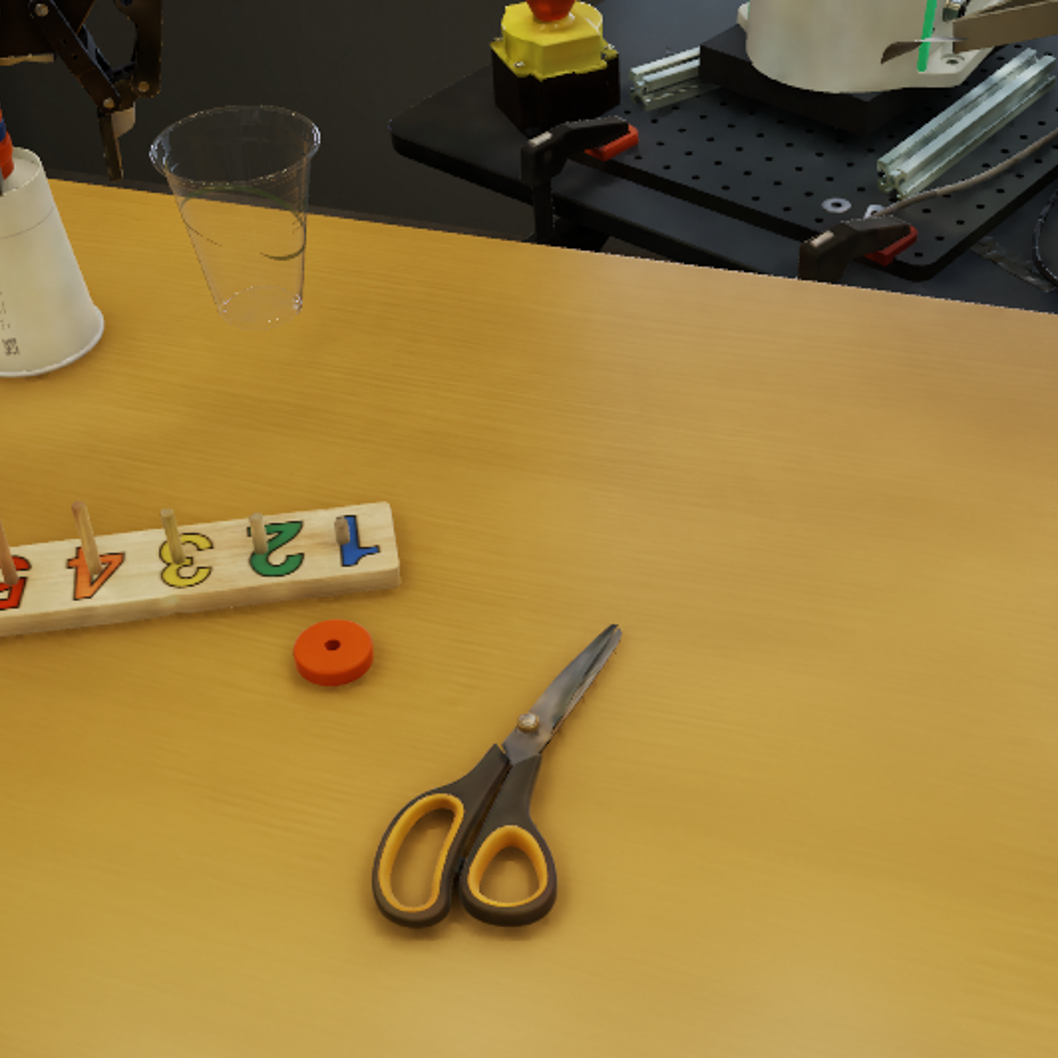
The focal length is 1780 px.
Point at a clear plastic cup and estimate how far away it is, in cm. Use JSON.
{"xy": [251, 225], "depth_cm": 99.7}
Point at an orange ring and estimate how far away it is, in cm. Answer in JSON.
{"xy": [331, 661], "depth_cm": 82.6}
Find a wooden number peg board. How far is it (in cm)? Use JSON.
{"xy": [8, 595], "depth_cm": 86.9}
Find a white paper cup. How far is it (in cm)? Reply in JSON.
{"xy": [32, 291], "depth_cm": 100.9}
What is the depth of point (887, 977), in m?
0.691
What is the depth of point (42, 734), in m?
0.814
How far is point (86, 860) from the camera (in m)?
0.756
